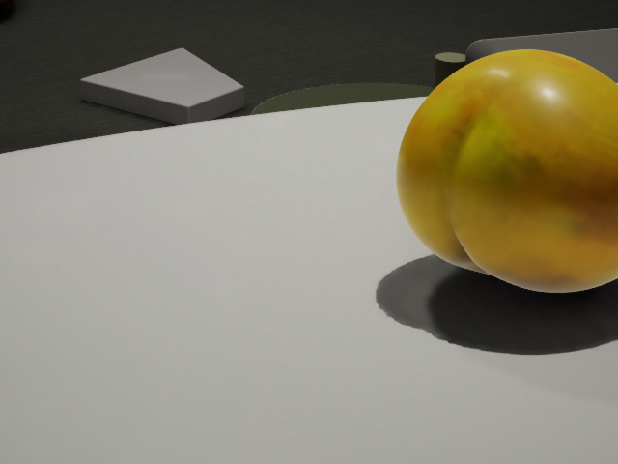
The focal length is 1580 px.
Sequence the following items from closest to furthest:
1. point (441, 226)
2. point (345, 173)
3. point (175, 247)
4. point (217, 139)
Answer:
point (441, 226)
point (175, 247)
point (345, 173)
point (217, 139)

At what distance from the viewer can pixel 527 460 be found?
0.295 metres

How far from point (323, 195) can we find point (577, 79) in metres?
0.108

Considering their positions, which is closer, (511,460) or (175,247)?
(511,460)

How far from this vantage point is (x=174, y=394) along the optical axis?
0.324 metres

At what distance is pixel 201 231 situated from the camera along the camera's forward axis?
0.413 meters

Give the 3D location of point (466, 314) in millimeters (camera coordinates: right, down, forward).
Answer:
(36, 19, 359)

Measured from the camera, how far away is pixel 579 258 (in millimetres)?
341

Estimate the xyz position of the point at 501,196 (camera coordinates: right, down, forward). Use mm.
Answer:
(41, -8, 338)

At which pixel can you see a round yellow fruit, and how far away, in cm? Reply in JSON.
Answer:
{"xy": [537, 149], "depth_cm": 33.6}

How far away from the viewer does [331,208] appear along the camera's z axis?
427mm

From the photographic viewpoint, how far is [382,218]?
0.419 meters

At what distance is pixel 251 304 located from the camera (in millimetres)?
367

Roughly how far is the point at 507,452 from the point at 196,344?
8.1 centimetres

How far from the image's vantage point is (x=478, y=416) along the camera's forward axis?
12.29 inches

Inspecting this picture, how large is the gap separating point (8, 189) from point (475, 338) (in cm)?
16.2

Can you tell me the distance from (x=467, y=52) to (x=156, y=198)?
1.427m

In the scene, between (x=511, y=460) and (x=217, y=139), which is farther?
(x=217, y=139)
